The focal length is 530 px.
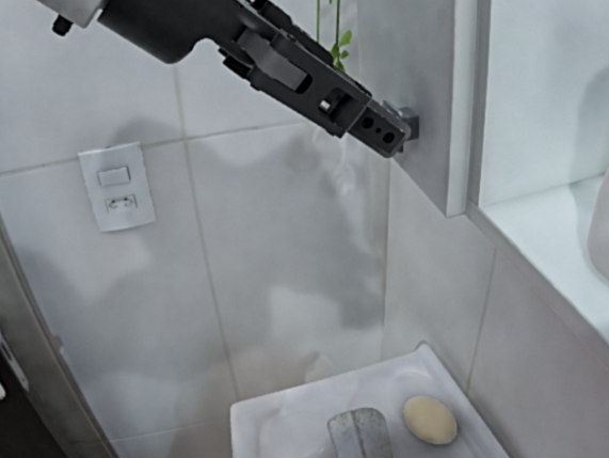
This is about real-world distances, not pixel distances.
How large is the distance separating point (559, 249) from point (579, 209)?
0.145 feet

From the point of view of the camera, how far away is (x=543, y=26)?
241 mm

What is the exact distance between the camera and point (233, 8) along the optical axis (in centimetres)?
22.0

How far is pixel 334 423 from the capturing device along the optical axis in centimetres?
56.9

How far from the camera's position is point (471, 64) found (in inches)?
10.04

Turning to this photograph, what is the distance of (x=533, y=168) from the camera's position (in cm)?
29.1

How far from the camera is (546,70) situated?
25.7 cm

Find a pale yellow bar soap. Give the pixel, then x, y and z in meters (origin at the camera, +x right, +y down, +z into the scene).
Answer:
(421, 410), at (0.142, 0.228, 0.623)

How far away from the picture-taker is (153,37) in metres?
0.226

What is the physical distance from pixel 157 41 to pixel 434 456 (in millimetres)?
575

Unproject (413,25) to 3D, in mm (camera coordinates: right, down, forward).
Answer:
(62, -118, 286)

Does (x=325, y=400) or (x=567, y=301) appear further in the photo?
(x=325, y=400)

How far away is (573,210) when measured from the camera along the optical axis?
0.283 meters

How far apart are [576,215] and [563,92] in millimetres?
72

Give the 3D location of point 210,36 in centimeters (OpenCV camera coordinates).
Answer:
(-4.4, -8.5, 22.5)

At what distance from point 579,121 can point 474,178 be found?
0.076 metres
